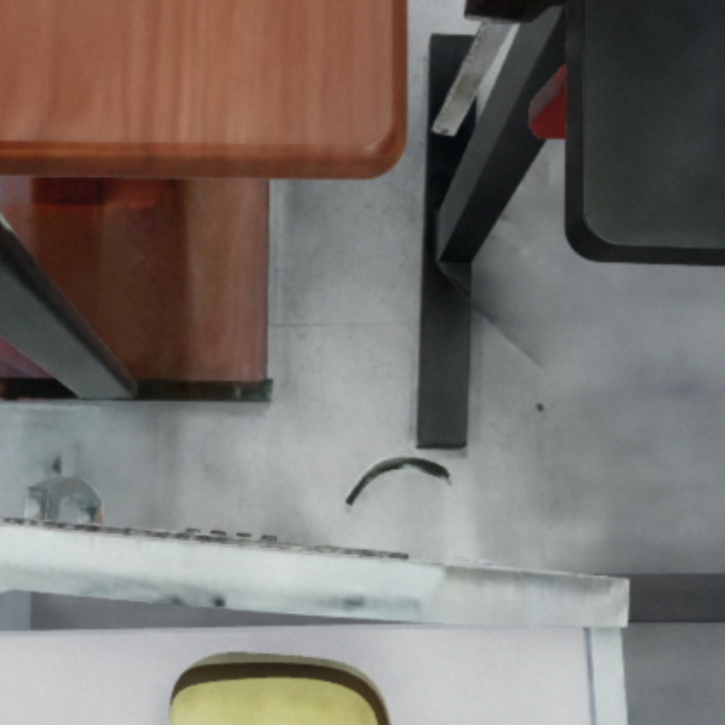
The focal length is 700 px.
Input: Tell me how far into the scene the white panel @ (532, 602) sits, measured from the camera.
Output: 166 millimeters
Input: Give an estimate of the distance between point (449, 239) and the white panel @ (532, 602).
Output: 868 millimeters
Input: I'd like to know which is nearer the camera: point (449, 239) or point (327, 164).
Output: point (327, 164)
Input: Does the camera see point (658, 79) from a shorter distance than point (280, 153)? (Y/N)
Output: N
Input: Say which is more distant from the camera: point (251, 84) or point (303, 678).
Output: point (251, 84)
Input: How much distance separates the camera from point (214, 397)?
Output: 971 millimeters
